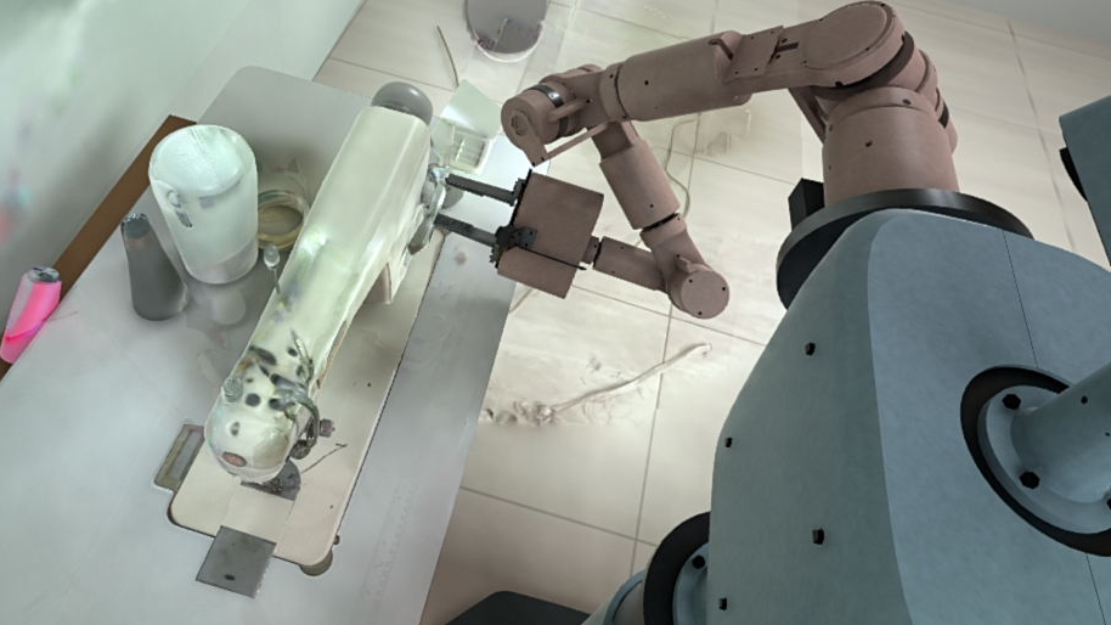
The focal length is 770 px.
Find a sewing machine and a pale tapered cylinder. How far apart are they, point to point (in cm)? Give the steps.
Sewing machine: pixel (271, 415), depth ≈ 68.5 cm
Pale tapered cylinder: pixel (209, 236), depth ≈ 94.0 cm
Gap in the image plane ≈ 20.8 cm
Depth gap = 94.0 - 68.5 = 25.5 cm
Distance = √(gap in the image plane² + depth gap²) = √(20.8² + 25.5²) = 32.9 cm
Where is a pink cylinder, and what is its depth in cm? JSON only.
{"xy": [43, 299], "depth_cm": 94.7}
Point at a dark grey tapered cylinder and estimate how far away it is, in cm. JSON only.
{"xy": [147, 271], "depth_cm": 91.0}
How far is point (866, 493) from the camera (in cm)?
34.5
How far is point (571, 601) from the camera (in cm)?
154.0
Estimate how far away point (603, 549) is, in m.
1.612
